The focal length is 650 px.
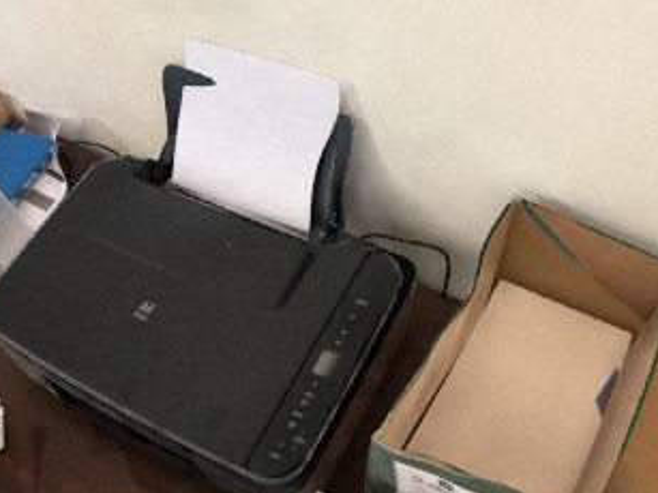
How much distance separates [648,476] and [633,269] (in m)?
0.247

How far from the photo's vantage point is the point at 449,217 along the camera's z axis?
0.776 metres

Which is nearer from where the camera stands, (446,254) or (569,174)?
(569,174)

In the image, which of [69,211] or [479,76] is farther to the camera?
[69,211]

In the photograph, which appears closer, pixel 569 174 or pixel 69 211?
pixel 569 174

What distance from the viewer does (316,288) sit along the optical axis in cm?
70.9

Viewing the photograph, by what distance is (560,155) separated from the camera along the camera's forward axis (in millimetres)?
622

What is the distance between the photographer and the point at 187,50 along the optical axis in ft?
2.504

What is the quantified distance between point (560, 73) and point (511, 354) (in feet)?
1.062

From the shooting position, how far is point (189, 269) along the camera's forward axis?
72.8 cm

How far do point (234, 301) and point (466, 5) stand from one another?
39.1 centimetres

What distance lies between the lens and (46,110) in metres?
1.065

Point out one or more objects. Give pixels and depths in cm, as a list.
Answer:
- white paper sheet [249, 129]: 77.5 cm
- black printer [168, 318]: 69.0 cm

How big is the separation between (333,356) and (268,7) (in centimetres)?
37.6

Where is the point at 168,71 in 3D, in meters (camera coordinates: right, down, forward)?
(-0.209, -0.223, 0.794)

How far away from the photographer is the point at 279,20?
664 mm

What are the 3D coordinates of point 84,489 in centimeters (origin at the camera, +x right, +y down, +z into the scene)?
(-30.5, 30.6, 73.0)

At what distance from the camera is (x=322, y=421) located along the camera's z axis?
62.0 centimetres
